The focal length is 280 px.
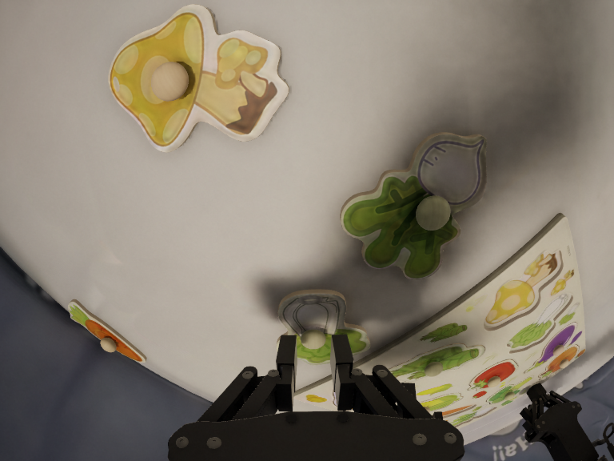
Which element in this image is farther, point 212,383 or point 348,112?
point 212,383

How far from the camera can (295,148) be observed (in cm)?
9.5

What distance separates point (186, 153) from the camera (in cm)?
9.5

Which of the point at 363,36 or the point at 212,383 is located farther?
the point at 212,383

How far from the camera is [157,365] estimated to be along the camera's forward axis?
0.18m

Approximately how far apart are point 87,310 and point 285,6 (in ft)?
0.69

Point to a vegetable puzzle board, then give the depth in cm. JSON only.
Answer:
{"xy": [514, 291], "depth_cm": 13.4}

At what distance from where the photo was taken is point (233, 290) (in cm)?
13.3

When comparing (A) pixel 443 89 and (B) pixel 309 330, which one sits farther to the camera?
(B) pixel 309 330

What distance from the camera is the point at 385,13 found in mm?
68

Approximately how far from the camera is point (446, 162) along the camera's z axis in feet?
0.31

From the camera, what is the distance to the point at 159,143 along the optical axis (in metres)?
0.09

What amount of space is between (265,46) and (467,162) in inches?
3.27

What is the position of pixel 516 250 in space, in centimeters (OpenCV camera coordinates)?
(11.1, 1.1, 12.0)

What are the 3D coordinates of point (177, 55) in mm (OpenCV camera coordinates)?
(-43, -57, 73)

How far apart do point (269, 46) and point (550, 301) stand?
0.22 m

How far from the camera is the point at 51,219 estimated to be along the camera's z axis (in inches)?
4.31

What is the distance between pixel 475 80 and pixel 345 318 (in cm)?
12.7
